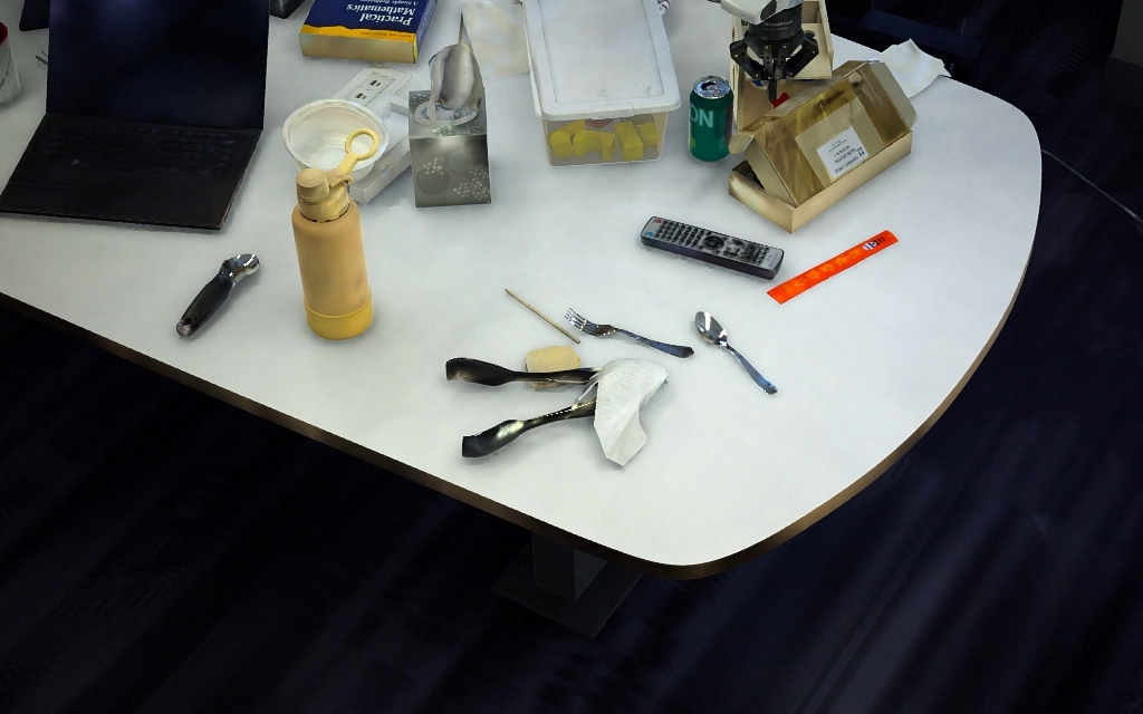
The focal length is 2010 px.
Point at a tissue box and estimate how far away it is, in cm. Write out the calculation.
Pixel: (452, 172)
Edges: (408, 126), (486, 122)
Size in the image = √((486 - 408)² + (126 - 122)²) = 78 px
Real size ≈ 11.0 cm
Distance = focal length × real size / size in the image = 2010 × 11.0 / 78 = 283.5 cm
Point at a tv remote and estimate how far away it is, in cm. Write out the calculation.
Pixel: (741, 256)
Edges: (641, 229), (781, 266)
Size in the image = √((781 - 641)² + (266 - 229)²) = 145 px
Real size ≈ 20.9 cm
Distance = focal length × real size / size in the image = 2010 × 20.9 / 145 = 289.7 cm
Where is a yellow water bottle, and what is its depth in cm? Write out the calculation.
Pixel: (325, 285)
Edges: (293, 232), (362, 234)
Size in the image = √((362 - 293)² + (234 - 232)²) = 69 px
Real size ≈ 9.0 cm
Distance = focal length × real size / size in the image = 2010 × 9.0 / 69 = 262.2 cm
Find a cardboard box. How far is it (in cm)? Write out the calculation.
Pixel: (825, 117)
Edges: (737, 200), (902, 90)
Size in the image = √((902 - 737)² + (200 - 90)²) = 198 px
Real size ≈ 30.2 cm
Distance = focal length × real size / size in the image = 2010 × 30.2 / 198 = 306.6 cm
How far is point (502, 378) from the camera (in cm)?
264.3
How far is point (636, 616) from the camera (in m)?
3.322
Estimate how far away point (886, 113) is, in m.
2.930
